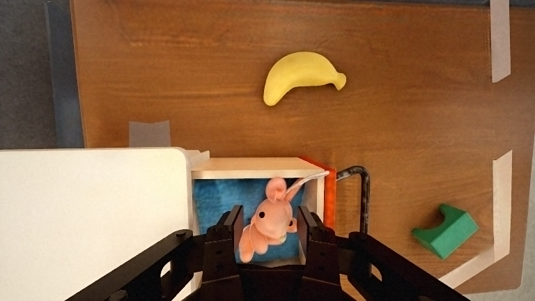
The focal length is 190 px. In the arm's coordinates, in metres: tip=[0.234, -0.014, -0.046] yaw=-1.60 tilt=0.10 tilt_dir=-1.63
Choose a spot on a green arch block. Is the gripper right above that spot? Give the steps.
Green arch block: pixel (458, 228)
Going straight down, the gripper lands at: (267, 207)
Offset right in the image ≈ 0.236 m
Offset up in the image ≈ -0.044 m
Image right, in the arm's axes = (cos(yaw), sin(yaw)) = (cos(-1.60), sin(-1.60)) = (-0.029, -1.000)
Image up, in the arm's axes = (-sin(yaw), cos(yaw)) = (1.000, -0.029)
Move = offset right × image right + offset up × image up = 0.236 × (-0.029, -1.000) + (-0.044) × (1.000, -0.029) = (-0.051, -0.235) m
Goal = tip + move = (0.234, -0.014) + (-0.051, -0.235) = (0.183, -0.249) m
Distance to move = √((-0.051)² + (-0.235)²) = 0.240 m
Lined up (within 0.02 m)? 0.240 ≥ 0.02, so no
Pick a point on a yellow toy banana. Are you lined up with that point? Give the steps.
Yellow toy banana: pixel (276, 82)
Going straight down, the gripper lands at: (267, 207)
Offset right in the image ≈ 0.011 m
Offset up in the image ≈ 0.122 m
Image right, in the arm's axes = (cos(yaw), sin(yaw)) = (cos(-1.60), sin(-1.60)) = (-0.029, -1.000)
Image up, in the arm's axes = (-sin(yaw), cos(yaw)) = (1.000, -0.029)
Move = offset right × image right + offset up × image up = 0.011 × (-0.029, -1.000) + 0.122 × (1.000, -0.029) = (0.122, -0.015) m
Goal = tip + move = (0.234, -0.014) + (0.122, -0.015) = (0.356, -0.029) m
Distance to move = √(0.122² + (-0.015)²) = 0.123 m
Lined up (within 0.02 m)? 0.123 ≥ 0.02, so no
